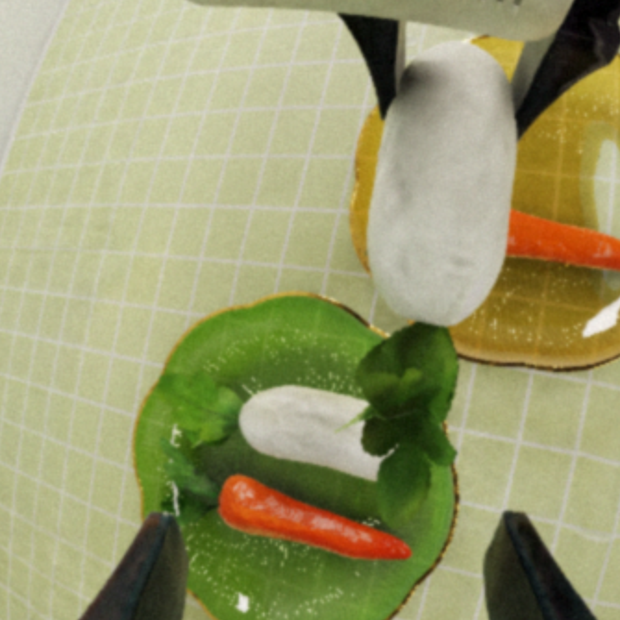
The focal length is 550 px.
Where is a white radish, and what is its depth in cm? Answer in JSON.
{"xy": [419, 198], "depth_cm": 18.0}
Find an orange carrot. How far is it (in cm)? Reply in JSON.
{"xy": [334, 530], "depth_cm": 36.6}
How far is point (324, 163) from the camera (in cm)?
41.5
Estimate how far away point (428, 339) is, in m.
0.201
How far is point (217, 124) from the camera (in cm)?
45.5
